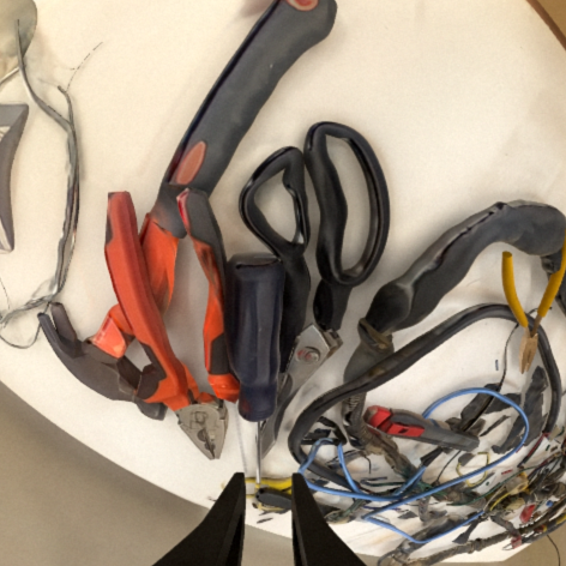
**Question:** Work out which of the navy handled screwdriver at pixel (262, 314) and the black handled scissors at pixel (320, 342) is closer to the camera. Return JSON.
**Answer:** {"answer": "navy handled screwdriver"}

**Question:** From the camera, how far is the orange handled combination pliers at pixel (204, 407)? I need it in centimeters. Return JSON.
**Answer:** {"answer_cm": 20.2}

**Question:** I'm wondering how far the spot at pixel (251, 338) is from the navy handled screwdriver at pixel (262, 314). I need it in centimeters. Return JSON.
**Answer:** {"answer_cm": 1.5}

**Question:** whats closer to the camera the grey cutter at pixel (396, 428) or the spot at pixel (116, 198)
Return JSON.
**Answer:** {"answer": "spot at pixel (116, 198)"}

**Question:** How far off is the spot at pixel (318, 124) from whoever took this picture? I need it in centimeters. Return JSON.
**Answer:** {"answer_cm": 14.5}

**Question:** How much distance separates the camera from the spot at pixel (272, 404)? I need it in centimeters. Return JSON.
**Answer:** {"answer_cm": 19.4}

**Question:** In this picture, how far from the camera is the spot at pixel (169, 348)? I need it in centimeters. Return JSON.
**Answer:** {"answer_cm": 18.2}

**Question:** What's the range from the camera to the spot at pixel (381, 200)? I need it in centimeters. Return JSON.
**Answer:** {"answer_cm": 15.5}

